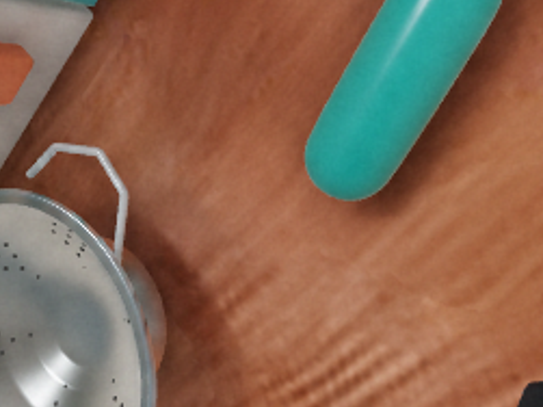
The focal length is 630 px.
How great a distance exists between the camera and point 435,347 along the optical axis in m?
0.191

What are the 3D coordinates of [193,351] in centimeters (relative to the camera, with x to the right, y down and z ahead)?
(-2.8, 5.2, 22.4)

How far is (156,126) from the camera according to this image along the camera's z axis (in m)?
0.217

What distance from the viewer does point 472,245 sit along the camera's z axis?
0.183 metres

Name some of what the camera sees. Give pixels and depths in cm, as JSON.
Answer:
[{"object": "silver container", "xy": [85, 338], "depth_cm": 23.0}]

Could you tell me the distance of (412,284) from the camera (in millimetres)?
191

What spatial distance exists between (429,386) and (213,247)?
7.8cm

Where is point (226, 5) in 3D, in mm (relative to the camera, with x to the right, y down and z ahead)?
(-15, -64, 201)

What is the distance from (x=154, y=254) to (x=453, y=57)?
121 millimetres

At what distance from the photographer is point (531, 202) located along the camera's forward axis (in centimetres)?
17.6

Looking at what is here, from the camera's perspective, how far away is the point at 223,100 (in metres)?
0.206

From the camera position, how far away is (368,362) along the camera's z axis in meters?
0.199

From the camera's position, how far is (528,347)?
181 millimetres

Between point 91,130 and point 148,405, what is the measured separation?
0.102 meters
